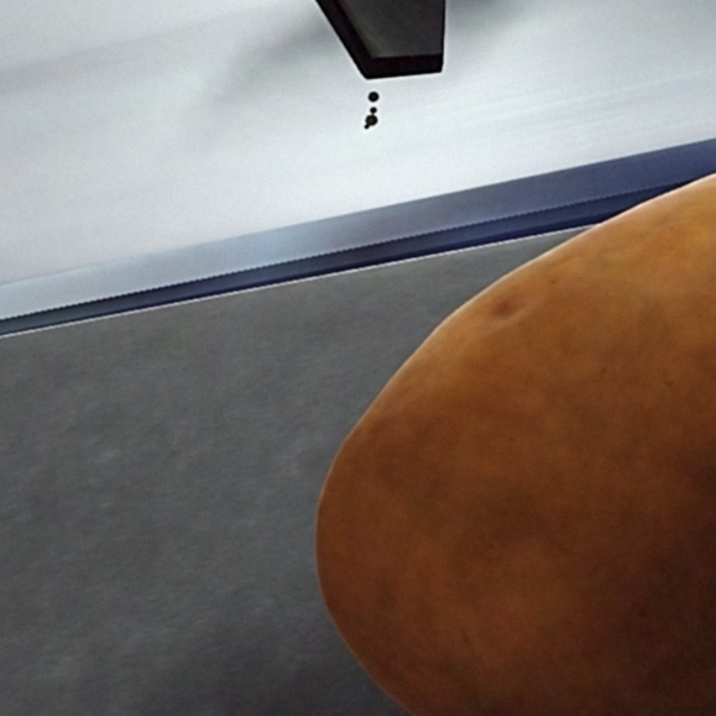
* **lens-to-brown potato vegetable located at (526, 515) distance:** 15 inches
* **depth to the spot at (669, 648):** 15 inches
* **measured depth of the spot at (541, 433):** 15 inches
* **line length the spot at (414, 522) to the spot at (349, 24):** 3 inches
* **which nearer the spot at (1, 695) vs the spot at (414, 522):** The spot at (414, 522)
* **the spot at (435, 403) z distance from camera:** 15 inches
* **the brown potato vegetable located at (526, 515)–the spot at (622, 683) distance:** 1 inch
